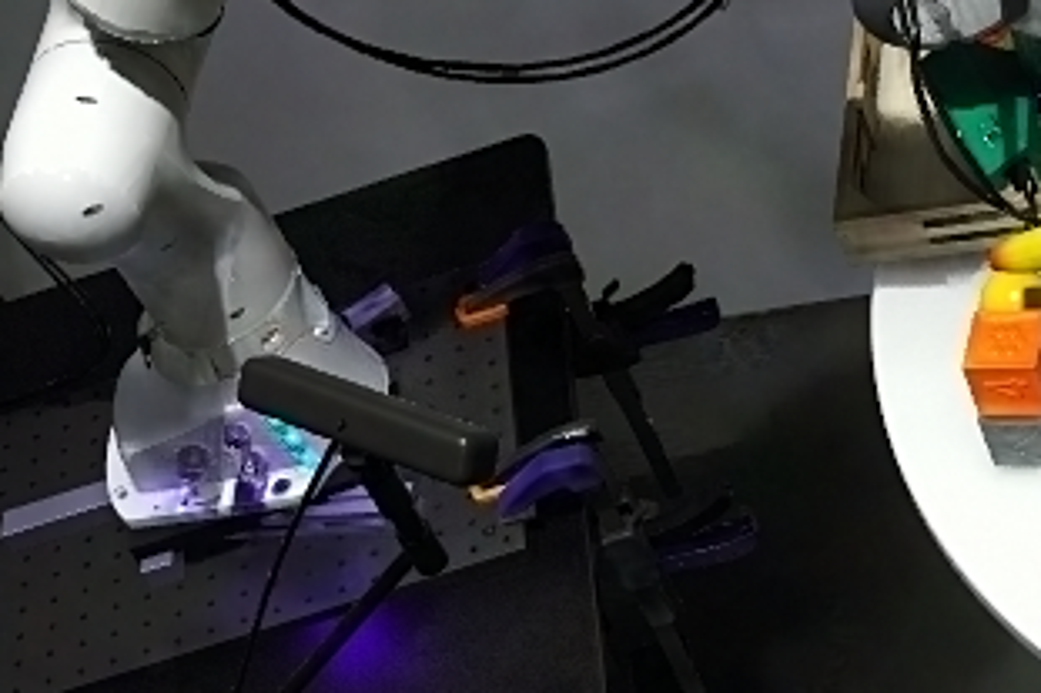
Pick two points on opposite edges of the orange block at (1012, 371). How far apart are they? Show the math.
Actual span ~ 7.3 cm
Opposite edges: (1012, 311), (1012, 415)
Span in the image = 415 - 311 = 104 px
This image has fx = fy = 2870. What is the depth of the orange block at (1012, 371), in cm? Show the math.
Depth = focal length * actual span / span in the image = 2870 * 7.3 / 104 = 201.5 cm
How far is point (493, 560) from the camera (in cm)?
206.3
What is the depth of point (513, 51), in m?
3.016
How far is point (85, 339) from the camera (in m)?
2.376
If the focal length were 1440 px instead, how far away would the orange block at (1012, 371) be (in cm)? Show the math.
Depth = focal length * actual span / span in the image = 1440 * 7.3 / 104 = 101.1 cm
